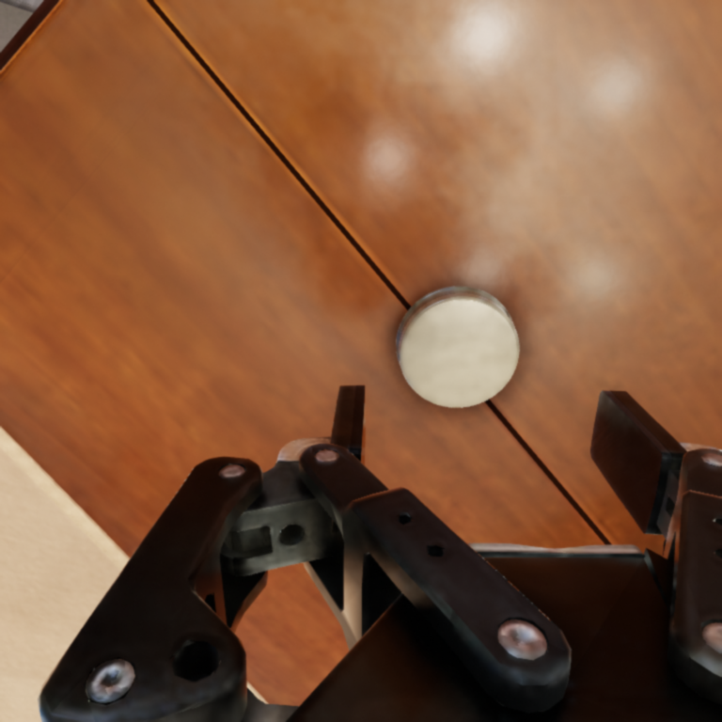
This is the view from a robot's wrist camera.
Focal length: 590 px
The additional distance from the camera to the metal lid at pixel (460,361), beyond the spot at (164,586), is 12.6cm.
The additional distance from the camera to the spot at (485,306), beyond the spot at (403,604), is 11.7cm.
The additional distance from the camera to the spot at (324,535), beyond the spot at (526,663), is 5.2cm.
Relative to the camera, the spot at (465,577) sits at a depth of 8.1cm.
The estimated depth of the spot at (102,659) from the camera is 7.3cm.
